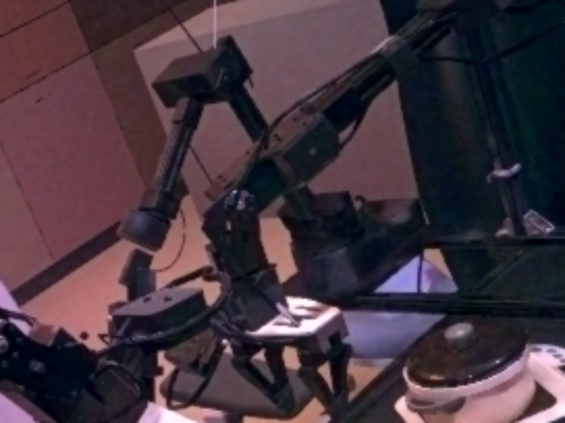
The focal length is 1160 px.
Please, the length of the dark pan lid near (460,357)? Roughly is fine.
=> 4 in
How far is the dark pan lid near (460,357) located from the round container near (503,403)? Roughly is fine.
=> 2 in
